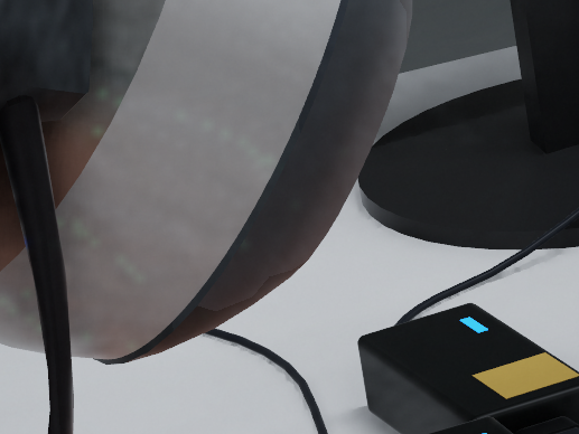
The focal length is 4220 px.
Given the spot at (63, 354) and the spot at (468, 376), return the one farther from the camera. Reply in plain English. -> It would be the spot at (468, 376).
closer to camera: the spot at (164, 128) or the spot at (324, 356)? Reply in plain English. -> The spot at (164, 128) is closer.
Checking: how far is the spot at (433, 341) from my camera right now? Reply in plain English. -> Looks like 1.52 meters.
Need depth of the spot at (342, 319) from the camera. Reply in plain English. -> The depth is 1.65 meters.
In this picture, how far from the camera is the spot at (376, 299)? Reply in plain English. -> About 1.66 meters from the camera.
Please give distance of the spot at (376, 299) from the spot at (164, 128). Reply in plain English. -> Approximately 1.10 meters.
